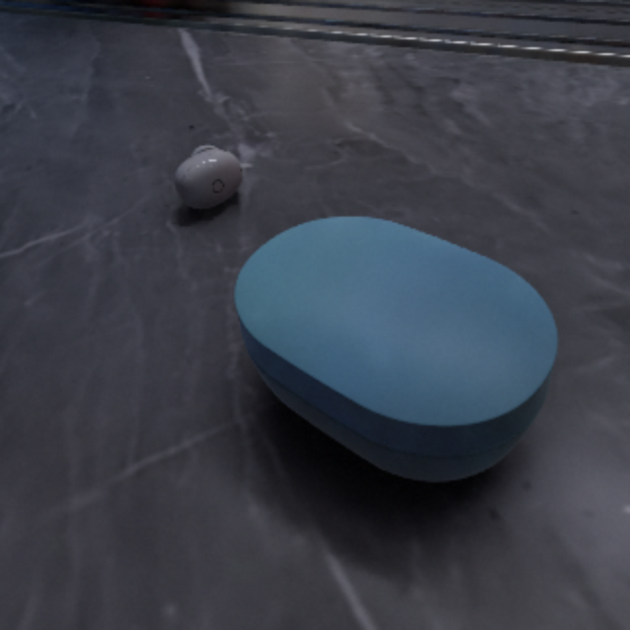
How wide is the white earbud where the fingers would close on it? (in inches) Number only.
0.8

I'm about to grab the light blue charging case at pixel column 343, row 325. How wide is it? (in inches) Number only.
2.2

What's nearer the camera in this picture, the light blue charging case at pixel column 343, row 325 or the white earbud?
light blue charging case

